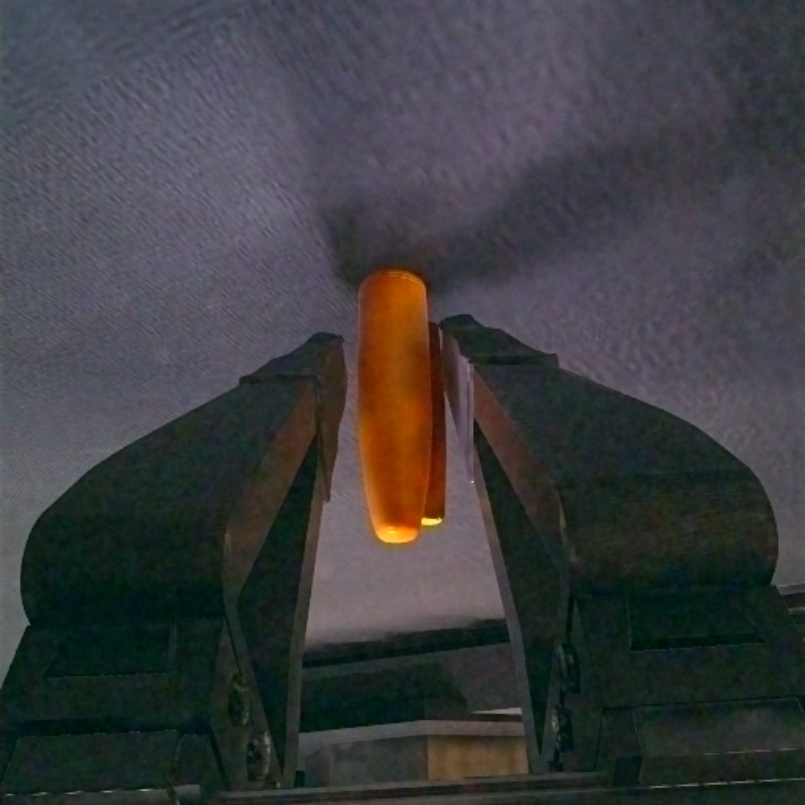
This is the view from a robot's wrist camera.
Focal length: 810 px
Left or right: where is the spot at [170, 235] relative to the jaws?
left

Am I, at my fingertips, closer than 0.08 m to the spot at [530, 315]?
yes

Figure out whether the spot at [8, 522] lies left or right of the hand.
left

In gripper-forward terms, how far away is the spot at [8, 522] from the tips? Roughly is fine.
5 cm

